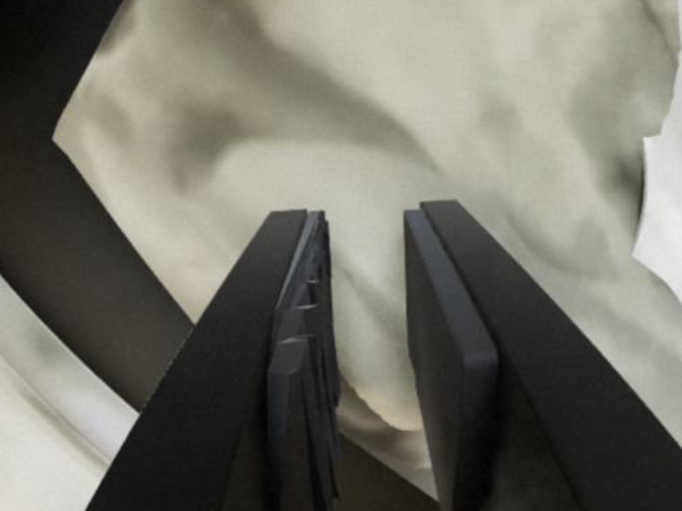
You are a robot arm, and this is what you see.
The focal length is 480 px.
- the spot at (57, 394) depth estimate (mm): 126
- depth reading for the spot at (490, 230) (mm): 87
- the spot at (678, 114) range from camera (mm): 93
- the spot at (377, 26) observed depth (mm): 87
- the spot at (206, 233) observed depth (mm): 93
